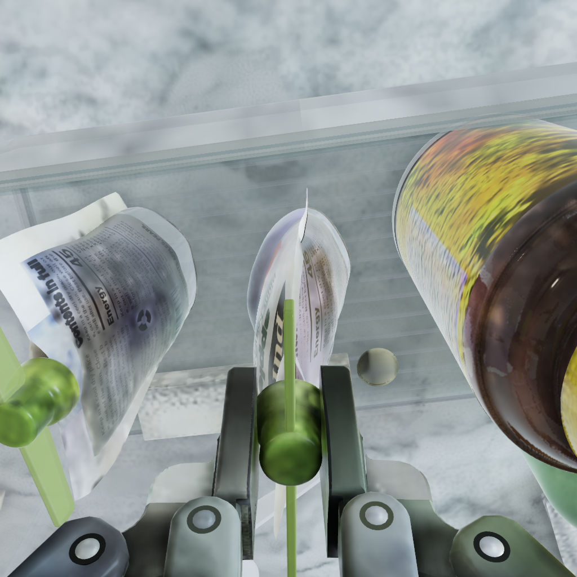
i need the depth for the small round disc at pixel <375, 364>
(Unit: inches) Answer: Its depth is about 11.5 in.
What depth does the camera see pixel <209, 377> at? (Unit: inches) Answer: 11.2 in.
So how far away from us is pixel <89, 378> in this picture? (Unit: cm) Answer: Around 19.2 cm.
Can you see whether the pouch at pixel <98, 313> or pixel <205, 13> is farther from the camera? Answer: Pixel <205, 13>, I'd say.
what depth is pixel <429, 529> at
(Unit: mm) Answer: About 113 mm.
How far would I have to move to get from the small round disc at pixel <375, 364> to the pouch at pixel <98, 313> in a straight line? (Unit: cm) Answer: About 13.9 cm apart.
